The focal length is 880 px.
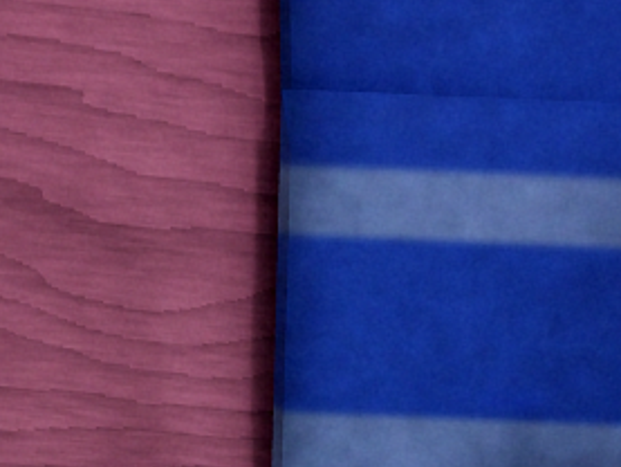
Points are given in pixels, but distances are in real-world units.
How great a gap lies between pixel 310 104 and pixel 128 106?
21 mm

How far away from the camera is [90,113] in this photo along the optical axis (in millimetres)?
95

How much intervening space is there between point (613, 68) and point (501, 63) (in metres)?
0.011

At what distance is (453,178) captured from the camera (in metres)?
0.086

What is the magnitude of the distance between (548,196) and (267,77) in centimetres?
3.2

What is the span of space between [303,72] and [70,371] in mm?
43

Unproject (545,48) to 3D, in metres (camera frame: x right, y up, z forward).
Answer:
(0.023, 0.018, 0.085)

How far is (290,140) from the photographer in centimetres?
8.6

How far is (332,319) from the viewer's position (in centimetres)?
8.8

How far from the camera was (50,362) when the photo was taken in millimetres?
99

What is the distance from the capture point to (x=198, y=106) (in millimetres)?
95

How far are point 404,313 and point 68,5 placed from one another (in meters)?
0.047

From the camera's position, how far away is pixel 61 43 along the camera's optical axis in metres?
0.094

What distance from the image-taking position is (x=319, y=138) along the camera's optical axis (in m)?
0.086

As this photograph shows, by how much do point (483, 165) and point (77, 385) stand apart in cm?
5.2

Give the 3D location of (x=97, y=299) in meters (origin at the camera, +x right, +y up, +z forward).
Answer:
(-0.024, -0.007, 0.098)

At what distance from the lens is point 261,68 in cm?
9.4

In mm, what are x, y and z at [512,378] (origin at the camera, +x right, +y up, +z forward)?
(21, -15, 89)
